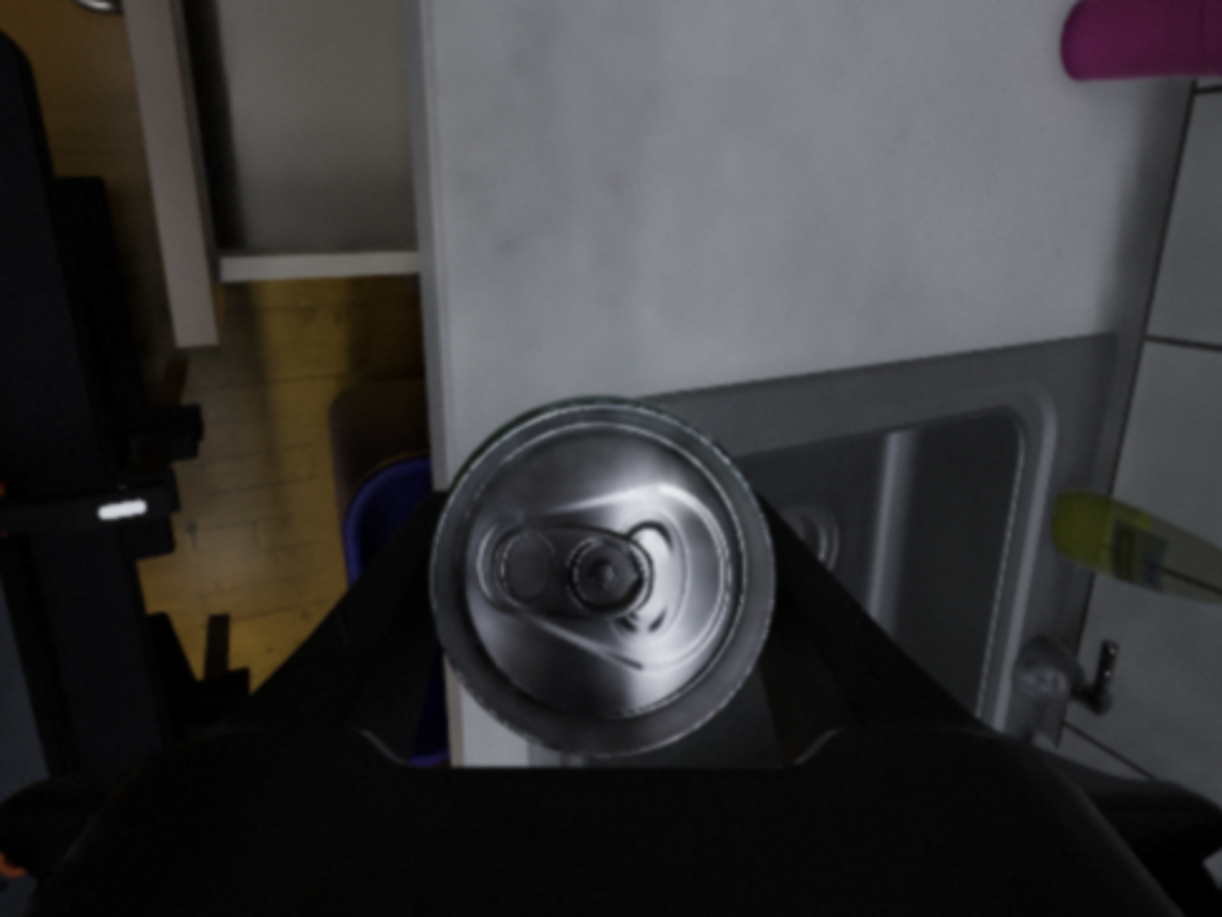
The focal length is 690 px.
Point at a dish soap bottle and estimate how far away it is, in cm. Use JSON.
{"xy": [1122, 545], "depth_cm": 55.7}
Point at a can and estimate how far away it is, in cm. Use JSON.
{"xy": [653, 575], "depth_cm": 10.6}
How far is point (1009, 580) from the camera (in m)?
0.619
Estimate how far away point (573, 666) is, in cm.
10.7
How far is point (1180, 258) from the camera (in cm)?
57.9
